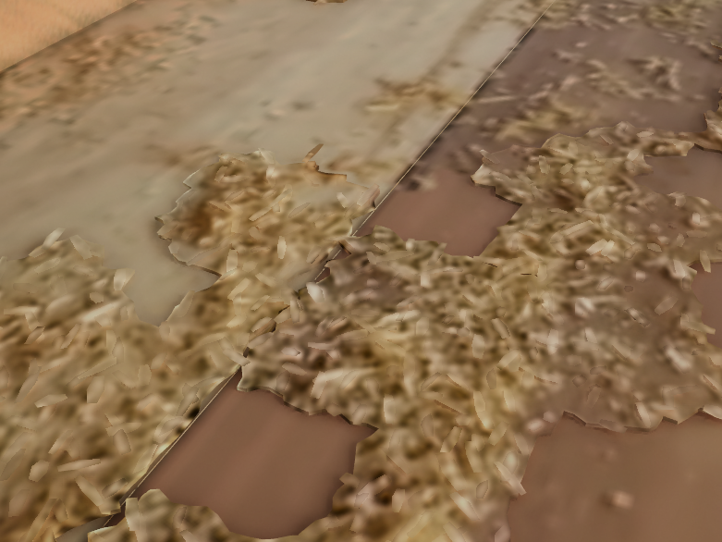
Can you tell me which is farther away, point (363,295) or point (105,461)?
Point (363,295), it's more distant.
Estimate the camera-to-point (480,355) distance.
Its depth is about 199 mm.
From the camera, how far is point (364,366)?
Close to 198 mm.
